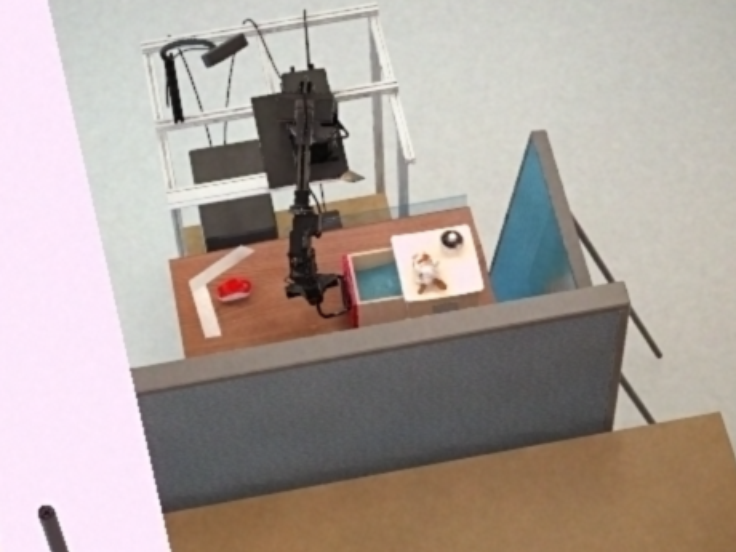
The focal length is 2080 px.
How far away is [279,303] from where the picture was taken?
13.062 ft

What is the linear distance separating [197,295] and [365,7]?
77.1 centimetres

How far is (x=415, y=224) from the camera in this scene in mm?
4073

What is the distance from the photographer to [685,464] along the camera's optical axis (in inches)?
151.32

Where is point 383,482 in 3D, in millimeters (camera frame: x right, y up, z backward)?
(28, -381, -3841)

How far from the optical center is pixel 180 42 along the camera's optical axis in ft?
12.974

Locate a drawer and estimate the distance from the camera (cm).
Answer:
[372,316], 391.3 cm

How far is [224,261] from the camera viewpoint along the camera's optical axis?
403.7cm

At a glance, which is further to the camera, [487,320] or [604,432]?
[604,432]

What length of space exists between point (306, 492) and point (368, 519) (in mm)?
128

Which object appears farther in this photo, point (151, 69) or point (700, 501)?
point (151, 69)

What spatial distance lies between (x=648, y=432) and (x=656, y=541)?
0.735 ft

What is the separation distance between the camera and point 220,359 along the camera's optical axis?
361.1cm

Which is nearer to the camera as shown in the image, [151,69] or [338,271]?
[338,271]

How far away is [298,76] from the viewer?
13.662ft

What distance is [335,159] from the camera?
13.524ft

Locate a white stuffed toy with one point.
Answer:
(420, 263)

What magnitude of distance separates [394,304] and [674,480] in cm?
60.9

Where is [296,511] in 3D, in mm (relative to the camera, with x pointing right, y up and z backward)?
(-130, -431, -3813)
